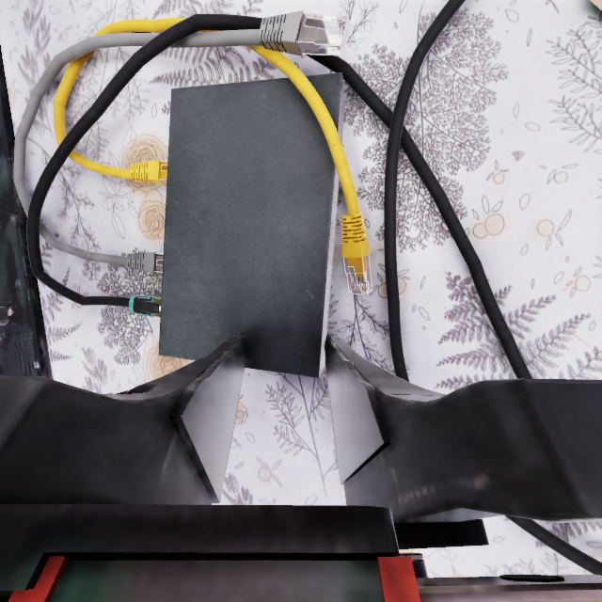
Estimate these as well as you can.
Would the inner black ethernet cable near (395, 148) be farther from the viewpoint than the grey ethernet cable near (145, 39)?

No

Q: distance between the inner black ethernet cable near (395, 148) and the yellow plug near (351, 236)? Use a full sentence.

The inner black ethernet cable near (395, 148) and the yellow plug near (351, 236) are 51 mm apart.

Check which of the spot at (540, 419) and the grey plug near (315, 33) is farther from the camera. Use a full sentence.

Out of the spot at (540, 419) and the grey plug near (315, 33), the one further from the camera is the grey plug near (315, 33).

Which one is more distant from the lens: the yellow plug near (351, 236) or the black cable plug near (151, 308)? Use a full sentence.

Ranking the yellow plug near (351, 236) and the black cable plug near (151, 308) by depth, the farther comes out as the black cable plug.

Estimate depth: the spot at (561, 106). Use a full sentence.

The spot at (561, 106) has a depth from the camera of 140 mm.

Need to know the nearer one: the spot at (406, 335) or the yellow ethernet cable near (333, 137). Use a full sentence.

Weighing the spot at (406, 335) against the yellow ethernet cable near (333, 137) for camera distance, the nearer is the yellow ethernet cable near (333, 137).

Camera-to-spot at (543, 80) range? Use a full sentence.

In this image, the depth of the spot at (543, 80) is roughly 141 mm.

